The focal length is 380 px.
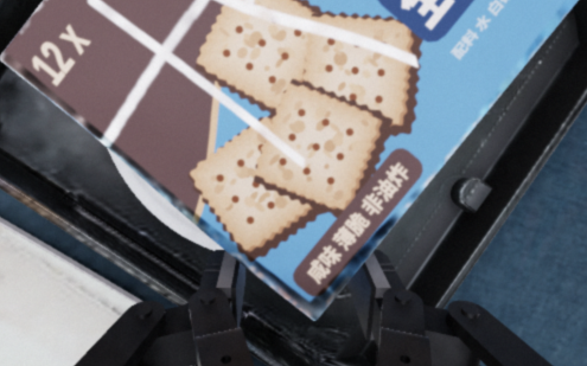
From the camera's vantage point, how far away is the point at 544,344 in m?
0.257

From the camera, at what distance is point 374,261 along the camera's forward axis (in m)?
0.146

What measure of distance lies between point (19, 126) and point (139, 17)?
0.145 meters

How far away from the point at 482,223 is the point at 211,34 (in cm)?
17.9

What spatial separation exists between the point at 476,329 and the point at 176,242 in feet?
0.556

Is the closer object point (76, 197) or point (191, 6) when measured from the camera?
point (191, 6)

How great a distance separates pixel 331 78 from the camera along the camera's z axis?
0.131m

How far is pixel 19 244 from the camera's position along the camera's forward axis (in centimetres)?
21.3

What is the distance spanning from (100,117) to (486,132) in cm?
21.9

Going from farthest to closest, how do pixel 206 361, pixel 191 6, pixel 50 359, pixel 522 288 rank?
pixel 522 288, pixel 50 359, pixel 191 6, pixel 206 361

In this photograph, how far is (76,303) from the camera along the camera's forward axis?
0.702 feet

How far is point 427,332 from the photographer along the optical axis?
11.9cm

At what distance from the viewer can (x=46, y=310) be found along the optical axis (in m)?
0.212

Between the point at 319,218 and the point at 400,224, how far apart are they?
0.121 metres

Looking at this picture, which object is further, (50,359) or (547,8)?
(50,359)

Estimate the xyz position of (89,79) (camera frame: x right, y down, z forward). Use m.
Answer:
(-0.070, -0.035, 0.127)

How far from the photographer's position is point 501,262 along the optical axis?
25.2 cm

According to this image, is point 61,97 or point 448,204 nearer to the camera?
point 61,97

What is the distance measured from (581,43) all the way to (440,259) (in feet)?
0.528

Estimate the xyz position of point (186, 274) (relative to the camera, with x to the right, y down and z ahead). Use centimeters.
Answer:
(-6.2, 5.3, 22.0)

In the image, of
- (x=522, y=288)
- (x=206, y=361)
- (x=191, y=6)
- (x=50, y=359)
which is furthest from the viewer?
(x=522, y=288)

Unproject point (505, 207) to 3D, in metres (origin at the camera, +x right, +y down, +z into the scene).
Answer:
(0.114, 0.013, 0.215)

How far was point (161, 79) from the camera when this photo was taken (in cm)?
12.8
